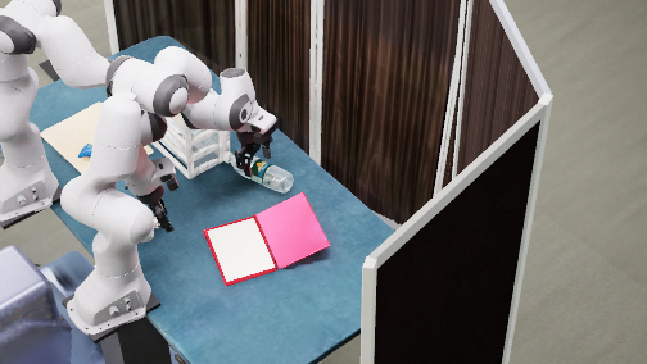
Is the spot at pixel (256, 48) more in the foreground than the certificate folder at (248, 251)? No
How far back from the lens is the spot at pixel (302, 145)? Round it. Approximately 4.2m
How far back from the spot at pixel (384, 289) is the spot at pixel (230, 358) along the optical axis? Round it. Approximately 1.0m
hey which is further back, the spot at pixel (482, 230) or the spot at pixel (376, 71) The spot at pixel (376, 71)
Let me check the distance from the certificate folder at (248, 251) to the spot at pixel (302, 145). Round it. Approximately 0.9m
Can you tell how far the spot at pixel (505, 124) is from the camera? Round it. Approximately 2.5m
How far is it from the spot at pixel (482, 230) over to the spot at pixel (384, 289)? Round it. Approximately 0.3m
